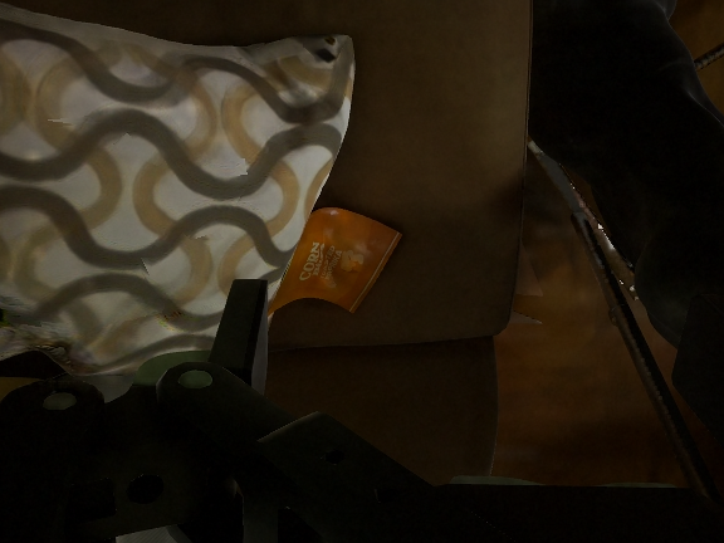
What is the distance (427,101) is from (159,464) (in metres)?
0.78

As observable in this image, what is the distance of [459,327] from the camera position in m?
1.03

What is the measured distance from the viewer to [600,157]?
3.199 feet

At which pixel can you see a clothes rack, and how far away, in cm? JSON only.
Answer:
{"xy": [679, 444], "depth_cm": 85.7}

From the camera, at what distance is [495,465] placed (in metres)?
1.77

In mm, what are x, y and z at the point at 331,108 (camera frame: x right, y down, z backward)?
(-32, -169, -795)

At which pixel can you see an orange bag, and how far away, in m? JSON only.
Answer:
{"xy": [317, 269], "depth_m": 0.932}

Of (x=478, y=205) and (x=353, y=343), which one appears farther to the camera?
(x=353, y=343)

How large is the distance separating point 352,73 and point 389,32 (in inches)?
2.24

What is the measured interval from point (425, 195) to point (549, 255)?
64.5 cm

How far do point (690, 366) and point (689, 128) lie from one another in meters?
0.79

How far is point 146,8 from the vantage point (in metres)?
0.81

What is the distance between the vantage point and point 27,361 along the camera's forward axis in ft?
4.10

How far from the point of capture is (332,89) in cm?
79.5

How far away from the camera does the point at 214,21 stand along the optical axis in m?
0.81

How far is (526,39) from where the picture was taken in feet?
2.78

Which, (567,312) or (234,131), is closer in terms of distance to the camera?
(234,131)

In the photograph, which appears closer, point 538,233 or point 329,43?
point 329,43

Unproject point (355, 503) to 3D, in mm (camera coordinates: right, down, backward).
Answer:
(-1, 25, -83)
